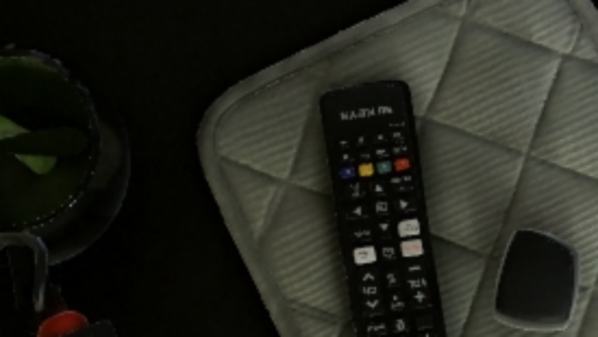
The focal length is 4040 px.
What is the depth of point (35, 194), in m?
1.999
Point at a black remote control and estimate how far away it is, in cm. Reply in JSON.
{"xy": [370, 255], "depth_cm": 196.4}
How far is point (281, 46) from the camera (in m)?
2.016
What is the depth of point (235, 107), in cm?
200.0
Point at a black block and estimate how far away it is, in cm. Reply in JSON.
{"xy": [544, 275], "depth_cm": 193.1}
